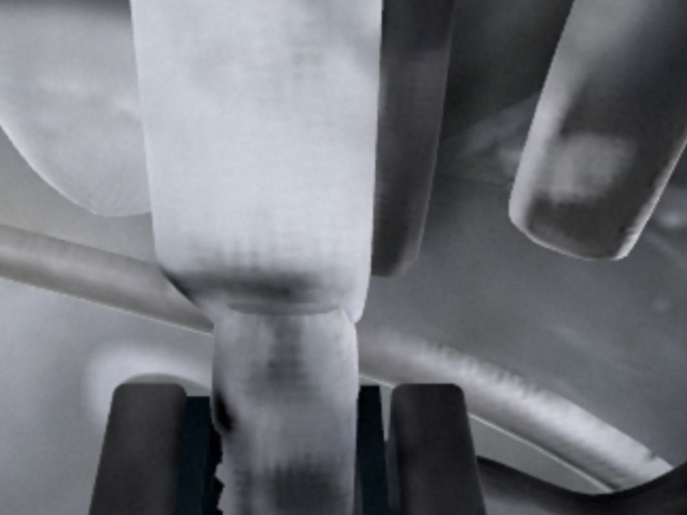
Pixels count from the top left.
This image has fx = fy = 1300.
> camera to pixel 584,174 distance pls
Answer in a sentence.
The distance between the lens and pixel 584,174 is 14.6 cm.
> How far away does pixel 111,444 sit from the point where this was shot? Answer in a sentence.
Pixel 111,444 lies at roughly 10.2 cm from the camera.
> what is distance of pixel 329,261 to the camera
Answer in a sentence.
Pixel 329,261 lies at roughly 9.7 cm from the camera.
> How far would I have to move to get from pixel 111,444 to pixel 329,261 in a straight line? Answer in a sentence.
The segment joining pixel 111,444 and pixel 329,261 has a length of 2.3 cm.
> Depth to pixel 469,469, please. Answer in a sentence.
From the viewpoint of this photo, pixel 469,469 is 10.1 cm away.
